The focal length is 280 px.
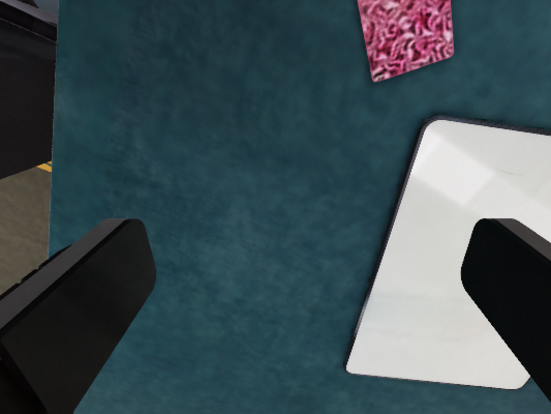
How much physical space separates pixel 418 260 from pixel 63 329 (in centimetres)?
26.7

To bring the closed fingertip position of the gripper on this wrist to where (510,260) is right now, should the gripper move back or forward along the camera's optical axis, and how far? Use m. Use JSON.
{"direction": "back", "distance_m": 0.024}

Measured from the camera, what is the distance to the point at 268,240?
26.5 centimetres

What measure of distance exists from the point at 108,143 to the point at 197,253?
119 millimetres

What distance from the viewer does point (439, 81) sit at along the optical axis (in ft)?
0.640

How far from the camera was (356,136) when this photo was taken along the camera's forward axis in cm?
21.7

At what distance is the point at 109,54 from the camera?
208mm

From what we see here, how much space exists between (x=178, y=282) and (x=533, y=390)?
0.457 metres

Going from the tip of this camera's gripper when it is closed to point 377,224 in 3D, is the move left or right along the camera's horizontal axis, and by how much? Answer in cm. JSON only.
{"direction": "right", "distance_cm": 8.4}

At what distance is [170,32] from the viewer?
19.8 centimetres

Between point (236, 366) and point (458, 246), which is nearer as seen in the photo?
point (458, 246)

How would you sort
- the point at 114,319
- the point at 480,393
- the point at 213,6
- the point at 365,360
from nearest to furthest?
the point at 114,319 → the point at 213,6 → the point at 365,360 → the point at 480,393

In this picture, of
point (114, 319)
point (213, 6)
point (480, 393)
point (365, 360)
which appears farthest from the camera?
point (480, 393)

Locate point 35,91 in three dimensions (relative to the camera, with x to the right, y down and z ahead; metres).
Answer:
(-0.275, -0.133, 0.347)

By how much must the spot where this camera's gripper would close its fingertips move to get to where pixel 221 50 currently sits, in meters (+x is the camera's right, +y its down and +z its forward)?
(-0.046, -0.118, 0.119)

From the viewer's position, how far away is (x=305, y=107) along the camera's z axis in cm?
21.1

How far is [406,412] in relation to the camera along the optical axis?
36.8 cm

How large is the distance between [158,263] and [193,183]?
0.316 ft

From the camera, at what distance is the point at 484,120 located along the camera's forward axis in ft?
0.668

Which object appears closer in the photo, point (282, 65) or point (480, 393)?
point (282, 65)

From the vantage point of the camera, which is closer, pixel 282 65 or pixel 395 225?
pixel 282 65

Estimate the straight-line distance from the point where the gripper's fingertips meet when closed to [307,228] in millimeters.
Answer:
177

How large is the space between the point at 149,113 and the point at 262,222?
0.124 m

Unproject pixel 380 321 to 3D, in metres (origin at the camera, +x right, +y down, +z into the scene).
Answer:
(0.113, 0.121, 0.291)

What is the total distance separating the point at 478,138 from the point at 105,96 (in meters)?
0.282

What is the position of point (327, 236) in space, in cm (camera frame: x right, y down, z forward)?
(4.9, 2.7, 25.9)

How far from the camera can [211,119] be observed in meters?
0.221
